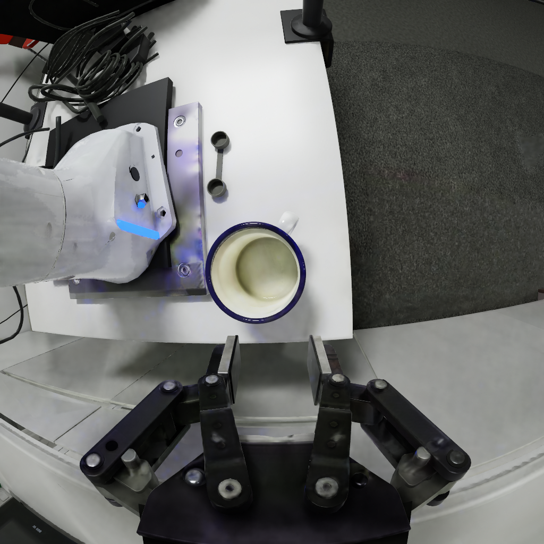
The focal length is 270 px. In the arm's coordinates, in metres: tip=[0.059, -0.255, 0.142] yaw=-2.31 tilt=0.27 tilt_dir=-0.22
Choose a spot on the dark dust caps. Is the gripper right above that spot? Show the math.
Dark dust caps: pixel (220, 143)
Where the gripper would land: (291, 299)
Error right in the image ≈ -0.091 m
Error up in the image ≈ 0.198 m
Image right, in the arm's axes = (cos(yaw), sin(yaw)) = (cos(-2.31), sin(-2.31)) = (-0.674, -0.739)
Image up, in the arm's axes = (-sin(yaw), cos(yaw)) = (0.739, -0.674)
Move = error right × image right + error up × image up = -0.091 × (-0.674, -0.739) + 0.198 × (0.739, -0.674) = (0.208, -0.066) m
Target = tip + move = (0.059, -0.255) + (0.208, -0.066) = (0.267, -0.321) m
Length of the move = √(0.208² + (-0.066)²) = 0.218 m
Lined up (within 0.02 m)? 0.218 ≥ 0.02, so no
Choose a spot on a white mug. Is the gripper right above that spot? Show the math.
White mug: pixel (255, 282)
Where the gripper would land: (291, 299)
Error right in the image ≈ -0.044 m
Error up in the image ≈ 0.021 m
Image right, in the arm's axes = (cos(yaw), sin(yaw)) = (cos(-2.31), sin(-2.31)) = (-0.674, -0.739)
Image up, in the arm's axes = (-sin(yaw), cos(yaw)) = (0.739, -0.674)
Move = error right × image right + error up × image up = -0.044 × (-0.674, -0.739) + 0.021 × (0.739, -0.674) = (0.045, 0.018) m
Target = tip + move = (0.059, -0.255) + (0.045, 0.018) = (0.104, -0.237) m
Length of the move = √(0.045² + 0.018²) = 0.048 m
Lined up (within 0.02 m)? 0.048 ≥ 0.02, so no
